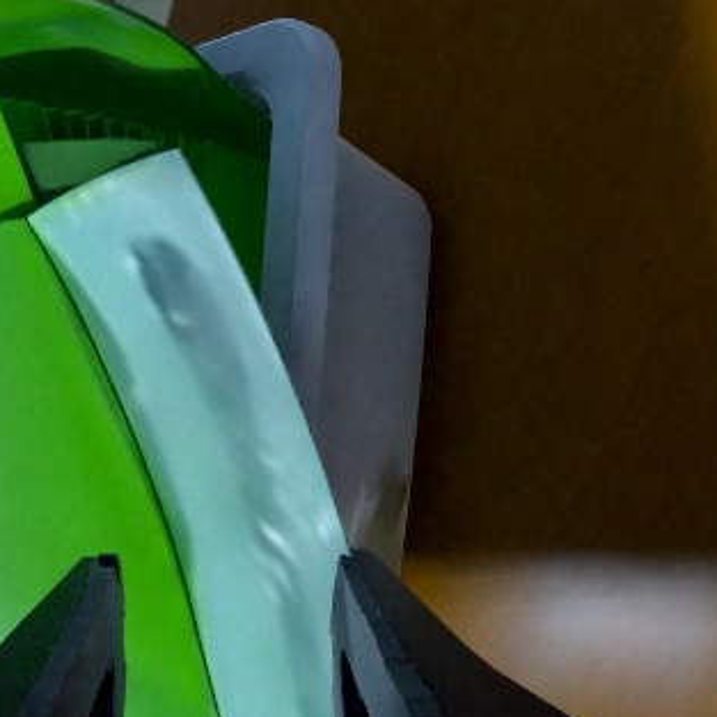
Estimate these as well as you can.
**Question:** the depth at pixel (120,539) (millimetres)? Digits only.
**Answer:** 145

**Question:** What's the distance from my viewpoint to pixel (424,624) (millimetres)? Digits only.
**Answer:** 74

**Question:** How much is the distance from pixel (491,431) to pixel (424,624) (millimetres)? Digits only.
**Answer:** 149

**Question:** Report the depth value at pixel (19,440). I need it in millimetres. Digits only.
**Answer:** 154

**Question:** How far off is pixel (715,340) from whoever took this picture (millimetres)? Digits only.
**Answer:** 170

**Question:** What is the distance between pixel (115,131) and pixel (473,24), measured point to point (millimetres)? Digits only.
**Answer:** 115

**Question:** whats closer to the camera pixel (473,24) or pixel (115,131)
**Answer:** pixel (115,131)

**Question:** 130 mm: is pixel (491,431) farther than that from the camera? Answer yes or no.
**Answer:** Yes.

